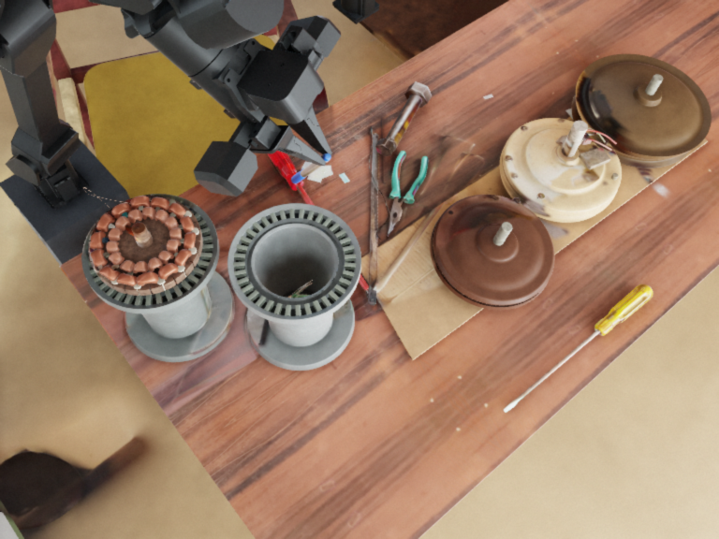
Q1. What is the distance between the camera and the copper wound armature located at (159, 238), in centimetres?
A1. 76.1 cm

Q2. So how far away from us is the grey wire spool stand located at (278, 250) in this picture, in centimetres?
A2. 83.4 cm

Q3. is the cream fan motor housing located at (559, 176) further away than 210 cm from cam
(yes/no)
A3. No

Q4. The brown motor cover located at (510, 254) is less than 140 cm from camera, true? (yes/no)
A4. Yes

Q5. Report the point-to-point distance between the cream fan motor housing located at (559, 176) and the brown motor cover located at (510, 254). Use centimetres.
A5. 15.8 cm

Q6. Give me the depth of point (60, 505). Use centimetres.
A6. 149.9 cm

